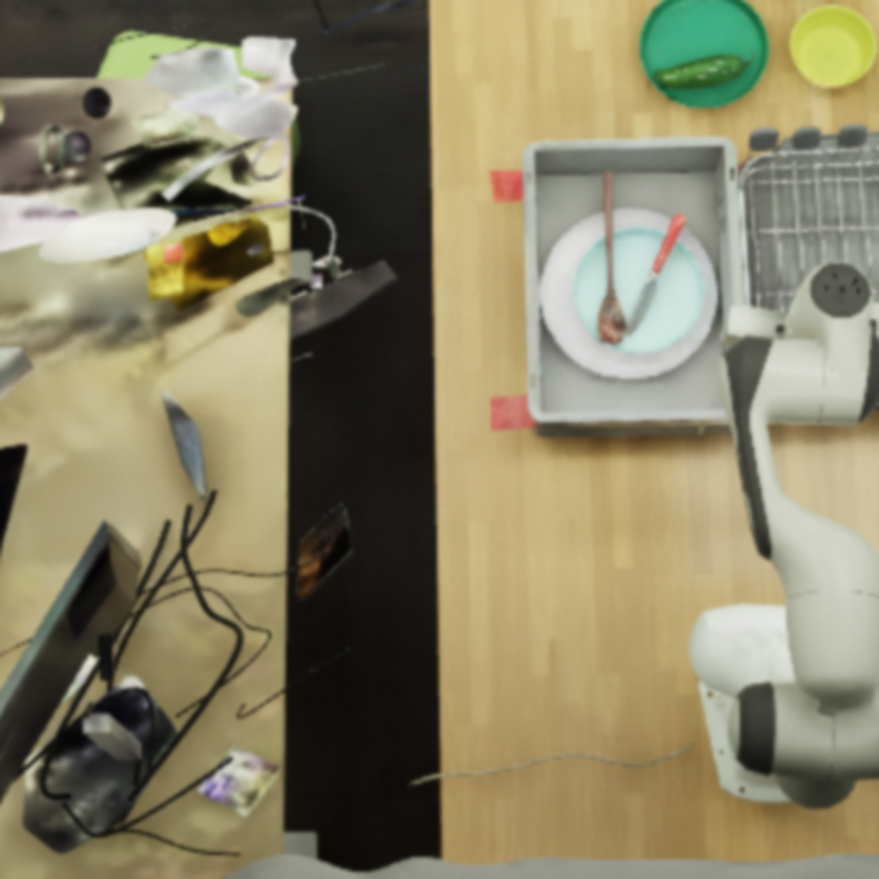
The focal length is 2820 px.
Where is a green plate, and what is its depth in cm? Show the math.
Pixel: (680, 32)
Endpoints: (659, 2), (749, 92)
Size in pixels = √((749 - 659)² + (92 - 2)²) = 127 px
Real size ≈ 18.4 cm
Distance from the camera = focal length × real size / size in pixels = 2820 × 18.4 / 127 = 408.6 cm
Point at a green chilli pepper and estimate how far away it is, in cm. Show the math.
Pixel: (682, 79)
Endpoints: (659, 81), (751, 63)
Size in pixels = √((751 - 659)² + (81 - 63)²) = 94 px
Real size ≈ 13.5 cm
Distance from the camera = focal length × real size / size in pixels = 2820 × 13.5 / 94 = 405.0 cm
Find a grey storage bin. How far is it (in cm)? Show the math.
Pixel: (562, 172)
Endpoints: (630, 139), (637, 434)
Size in pixels = √((637 - 630)² + (434 - 139)²) = 295 px
Real size ≈ 40.7 cm
Distance from the camera = focal length × real size / size in pixels = 2820 × 40.7 / 295 = 389.1 cm
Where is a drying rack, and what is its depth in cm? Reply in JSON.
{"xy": [809, 140], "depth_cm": 388.0}
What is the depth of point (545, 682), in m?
3.82
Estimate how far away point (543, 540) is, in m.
3.87
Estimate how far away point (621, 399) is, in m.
3.91
